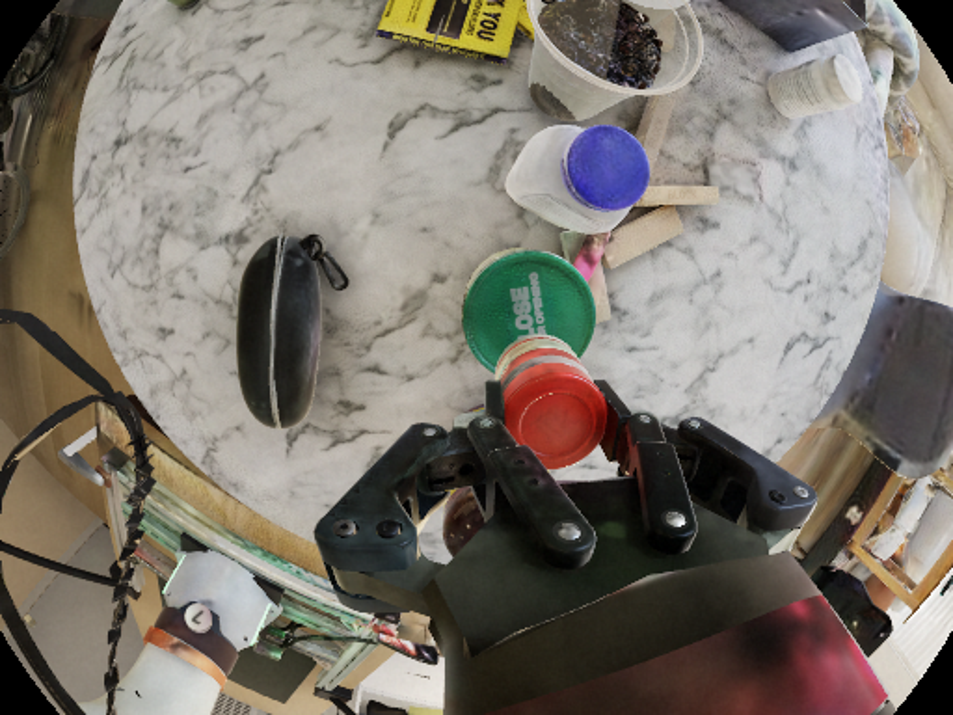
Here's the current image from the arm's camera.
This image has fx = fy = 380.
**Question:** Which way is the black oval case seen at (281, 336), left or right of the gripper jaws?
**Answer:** Left.

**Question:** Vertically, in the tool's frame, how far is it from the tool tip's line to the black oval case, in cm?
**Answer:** Up: 1.1 cm.

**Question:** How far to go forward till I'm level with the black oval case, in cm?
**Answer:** About 7.0 cm.

